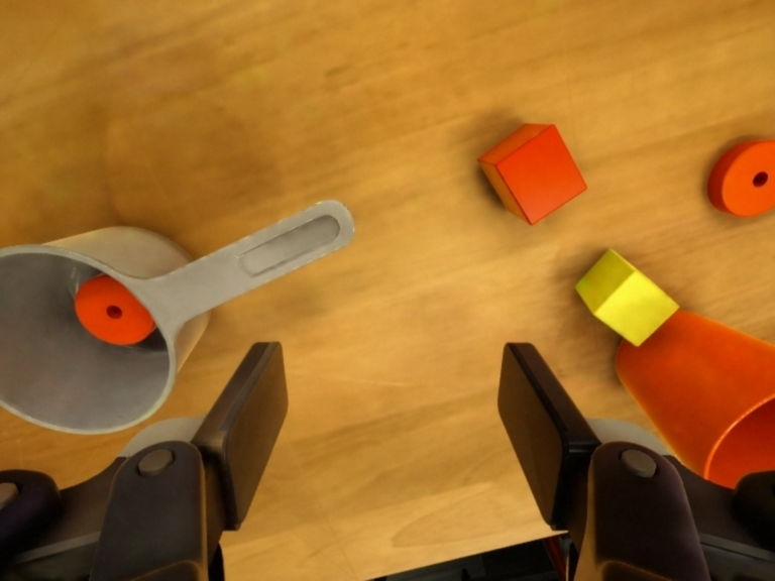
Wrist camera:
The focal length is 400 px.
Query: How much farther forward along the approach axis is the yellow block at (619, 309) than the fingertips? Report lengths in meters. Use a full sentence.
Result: The forward offset of the yellow block at (619, 309) from the gripper's fingertips along the tool axis is 0.087 meters.
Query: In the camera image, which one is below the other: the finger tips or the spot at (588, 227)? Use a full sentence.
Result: In the camera image, the finger tips are below the spot at (588, 227).
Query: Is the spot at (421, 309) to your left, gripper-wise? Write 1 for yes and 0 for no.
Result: 0
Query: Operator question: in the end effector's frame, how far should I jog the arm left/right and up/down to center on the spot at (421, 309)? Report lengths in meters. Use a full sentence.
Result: To center the spot at (421, 309) on the tool axis, the gripper moves 0.018 meters to the right and 0.033 meters down.
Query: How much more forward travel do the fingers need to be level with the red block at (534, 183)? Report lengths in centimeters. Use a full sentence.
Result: Along the gripper's pointing direction, the red block at (534, 183) lies ahead of the fingertips by 8.0 centimeters.
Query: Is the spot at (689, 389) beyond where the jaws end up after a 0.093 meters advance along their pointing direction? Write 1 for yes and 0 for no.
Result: 0
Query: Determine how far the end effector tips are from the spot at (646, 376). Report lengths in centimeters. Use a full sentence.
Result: Right now, the spot at (646, 376) is 17.0 centimeters from the gripper tips.
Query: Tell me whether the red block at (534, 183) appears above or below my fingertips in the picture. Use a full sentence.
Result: In the picture, the red block at (534, 183) is above the fingertips.
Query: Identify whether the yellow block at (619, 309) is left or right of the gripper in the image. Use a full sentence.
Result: To grasp the yellow block at (619, 309), the jaws have to slide right.
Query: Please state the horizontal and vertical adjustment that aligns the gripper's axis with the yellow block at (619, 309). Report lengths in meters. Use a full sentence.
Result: Aligning the claw with the yellow block at (619, 309) in the tool frame takes 0.114 meters to the right and 0.022 meters down.
